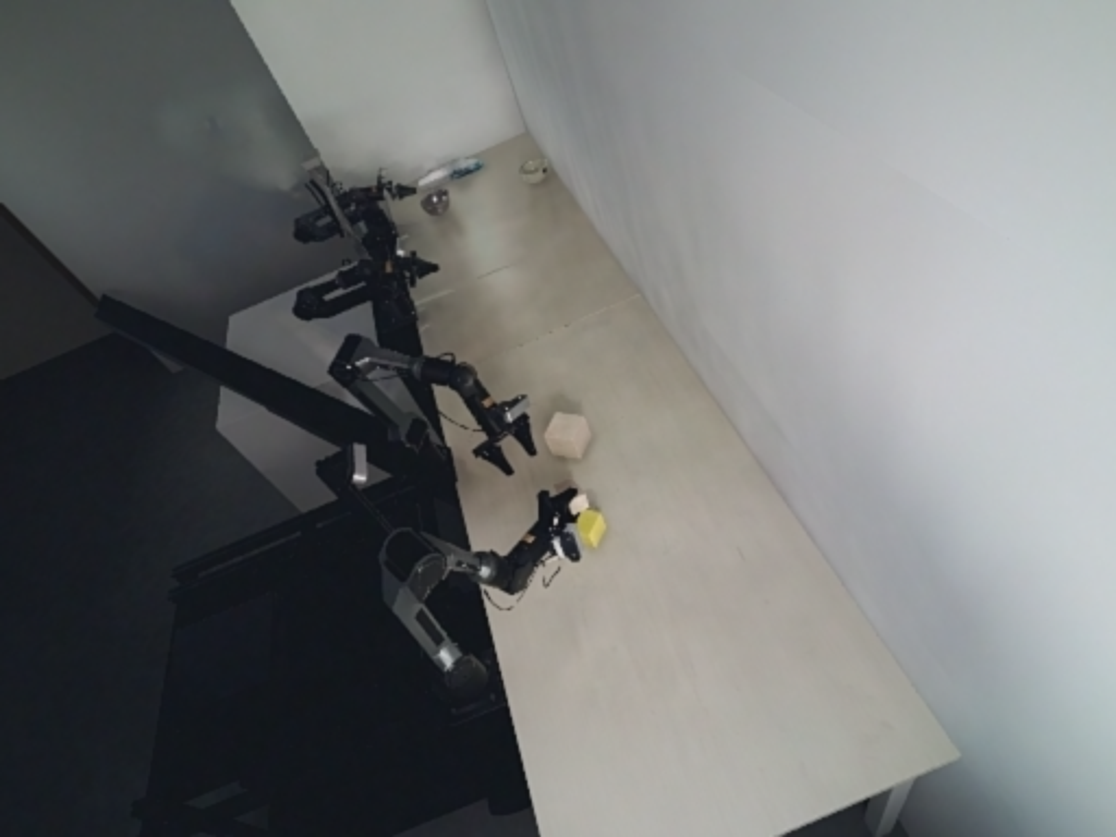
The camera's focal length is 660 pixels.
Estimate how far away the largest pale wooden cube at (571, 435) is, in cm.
171.6
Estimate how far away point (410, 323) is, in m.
2.262
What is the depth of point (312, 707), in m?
1.441
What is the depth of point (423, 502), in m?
1.751
